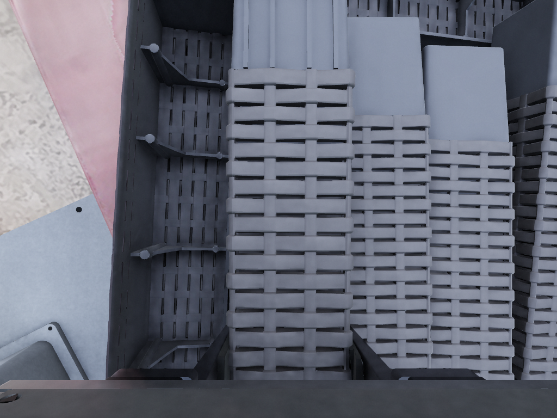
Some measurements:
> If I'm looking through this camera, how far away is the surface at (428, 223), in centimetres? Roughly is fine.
The camera is 20 cm from the surface at (428, 223).
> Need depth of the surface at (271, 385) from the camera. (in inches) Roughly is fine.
Looks like 3 in.
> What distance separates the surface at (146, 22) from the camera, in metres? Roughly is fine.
The camera is 0.21 m from the surface at (146, 22).
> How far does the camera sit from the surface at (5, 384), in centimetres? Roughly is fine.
That's 9 cm.
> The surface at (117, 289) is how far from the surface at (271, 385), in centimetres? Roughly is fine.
My estimate is 13 cm.
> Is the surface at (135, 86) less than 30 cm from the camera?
yes
